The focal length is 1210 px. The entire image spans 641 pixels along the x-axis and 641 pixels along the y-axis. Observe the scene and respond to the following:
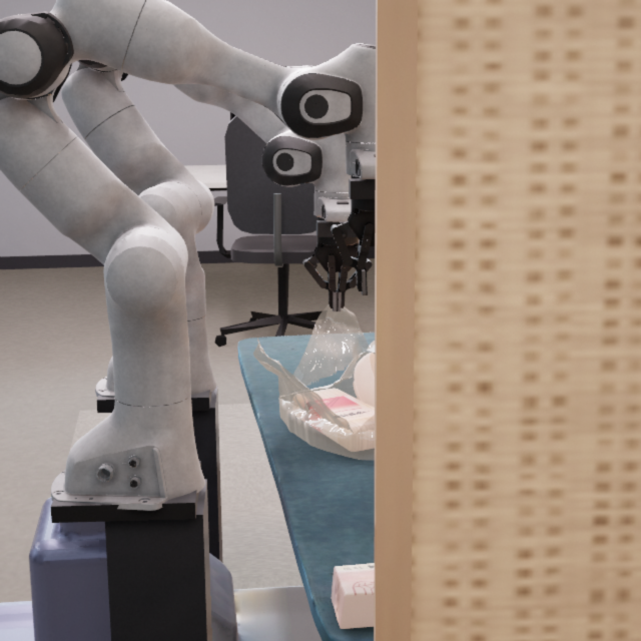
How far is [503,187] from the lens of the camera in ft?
3.093

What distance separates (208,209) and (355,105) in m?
0.655

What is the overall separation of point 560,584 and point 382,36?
0.477m

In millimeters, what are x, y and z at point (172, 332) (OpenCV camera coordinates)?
(-205, 16, 1685)

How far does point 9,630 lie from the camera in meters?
2.305

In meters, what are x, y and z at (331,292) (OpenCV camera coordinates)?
(0.019, -0.050, 2.202)

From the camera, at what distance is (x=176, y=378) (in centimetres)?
171.9

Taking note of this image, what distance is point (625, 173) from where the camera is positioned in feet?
3.095

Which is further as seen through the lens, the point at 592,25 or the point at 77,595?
the point at 77,595

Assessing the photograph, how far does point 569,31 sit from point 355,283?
1296 millimetres

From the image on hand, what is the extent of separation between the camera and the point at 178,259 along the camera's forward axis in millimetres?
1643

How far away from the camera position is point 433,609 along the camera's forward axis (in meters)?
1.026

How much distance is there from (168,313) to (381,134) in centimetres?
78.9

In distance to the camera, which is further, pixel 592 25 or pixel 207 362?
pixel 207 362

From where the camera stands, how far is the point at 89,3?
158.5 cm

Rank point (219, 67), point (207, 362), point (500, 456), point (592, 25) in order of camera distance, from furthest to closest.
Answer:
point (207, 362), point (219, 67), point (500, 456), point (592, 25)

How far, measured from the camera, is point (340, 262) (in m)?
2.186
